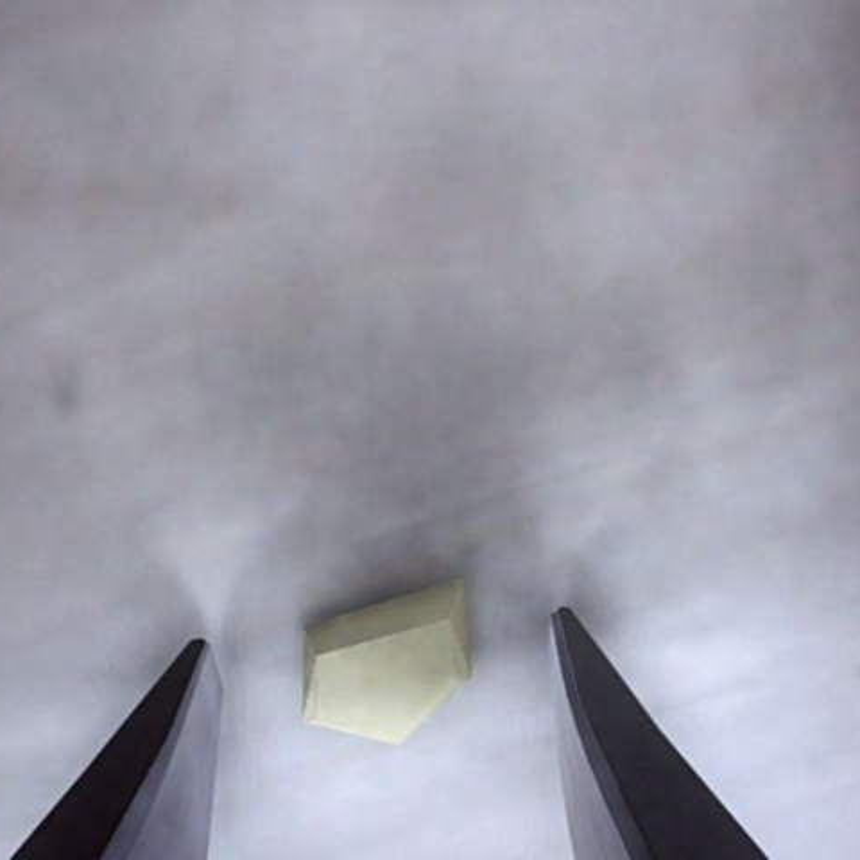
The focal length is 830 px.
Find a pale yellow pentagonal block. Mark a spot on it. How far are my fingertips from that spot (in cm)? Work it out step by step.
Where the fingertips would meet: at (390, 670), depth ≈ 10.7 cm
Pale yellow pentagonal block: at (389, 658), depth ≈ 10.7 cm
Ahead = object depth − fingertip depth = 10.7 − 10.7 = 0.0 cm
Right of the fingertips ≈ 0.0 cm
Down from the fingertips ≈ -0.2 cm
Straight-line distance = √(ahead² + right² + down²) = √(0.0² + 0.0² + (-0.2)²) = 0.2 cm
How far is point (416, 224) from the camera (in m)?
0.097
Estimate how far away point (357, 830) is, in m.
0.119
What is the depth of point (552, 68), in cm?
9.4
